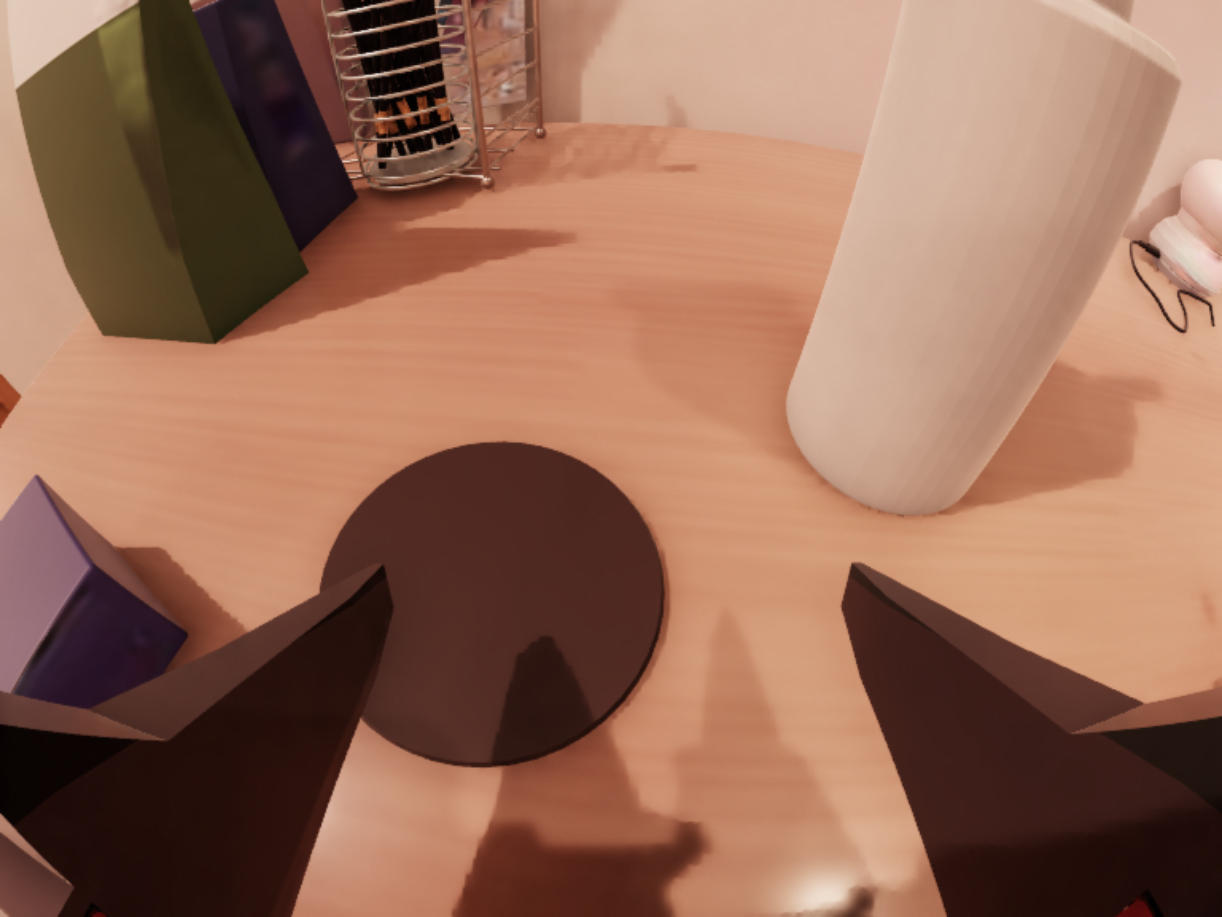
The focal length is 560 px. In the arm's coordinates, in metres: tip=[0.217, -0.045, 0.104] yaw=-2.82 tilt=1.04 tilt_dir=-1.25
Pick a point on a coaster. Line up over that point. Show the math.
Coaster: at (541, 573)
Spot straight below the gripper: (617, 654)
Gap right in the image ≈ -0.018 m
Gap up in the image ≈ 0.021 m
Image right, in the arm's axes = (cos(yaw), sin(yaw)) = (cos(-2.82), sin(-2.82)) = (-0.949, -0.316)
Image up, in the arm's axes = (-sin(yaw), cos(yaw)) = (0.316, -0.949)
Move = gap right * image right + gap up * image up = -0.018 * (-0.949, -0.316) + 0.021 * (0.316, -0.949) = (0.024, -0.014) m
Target = tip + move = (0.217, -0.045) + (0.024, -0.014) = (0.241, -0.059) m
Length of the move = sqrt(0.024^2 + (-0.014)^2) = 0.028 m
Lined up already (within 0.02 m)? 0.028 >= 0.02, so no
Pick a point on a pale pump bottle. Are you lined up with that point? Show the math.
Pale pump bottle: at (969, 183)
Spot straight below the gripper: (617, 654)
Gap right in the image ≈ 0.068 m
Gap up in the image ≈ 0.051 m
Image right, in the arm's axes = (cos(yaw), sin(yaw)) = (cos(-2.82), sin(-2.82)) = (-0.949, -0.316)
Image up, in the arm's axes = (-sin(yaw), cos(yaw)) = (0.316, -0.949)
Move = gap right * image right + gap up * image up = 0.068 * (-0.949, -0.316) + 0.051 * (0.316, -0.949) = (-0.048, -0.070) m
Target = tip + move = (0.217, -0.045) + (-0.048, -0.070) = (0.169, -0.115) m
Length of the move = sqrt((-0.048)^2 + (-0.070)^2) = 0.085 m
Lined up (within 0.02 m)? 0.085 >= 0.02, so no
